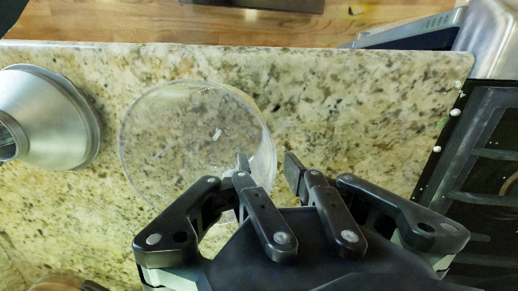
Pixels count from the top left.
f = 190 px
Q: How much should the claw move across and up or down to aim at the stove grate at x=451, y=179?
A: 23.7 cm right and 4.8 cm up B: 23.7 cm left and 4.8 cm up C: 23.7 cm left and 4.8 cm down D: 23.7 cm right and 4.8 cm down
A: D
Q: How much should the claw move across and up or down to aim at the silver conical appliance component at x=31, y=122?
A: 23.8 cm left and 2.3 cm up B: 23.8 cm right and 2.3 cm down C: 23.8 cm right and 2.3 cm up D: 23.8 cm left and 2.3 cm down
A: A
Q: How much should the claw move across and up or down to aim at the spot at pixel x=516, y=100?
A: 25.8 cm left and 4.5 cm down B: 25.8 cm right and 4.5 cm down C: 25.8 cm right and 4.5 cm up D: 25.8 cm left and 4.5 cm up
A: C
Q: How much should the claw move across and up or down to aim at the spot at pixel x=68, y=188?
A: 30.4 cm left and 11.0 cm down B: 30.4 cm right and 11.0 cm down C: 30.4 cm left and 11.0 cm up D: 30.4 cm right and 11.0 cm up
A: A
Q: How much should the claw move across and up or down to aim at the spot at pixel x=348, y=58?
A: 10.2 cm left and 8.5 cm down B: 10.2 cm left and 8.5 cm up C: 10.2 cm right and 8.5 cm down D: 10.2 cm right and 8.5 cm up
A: D
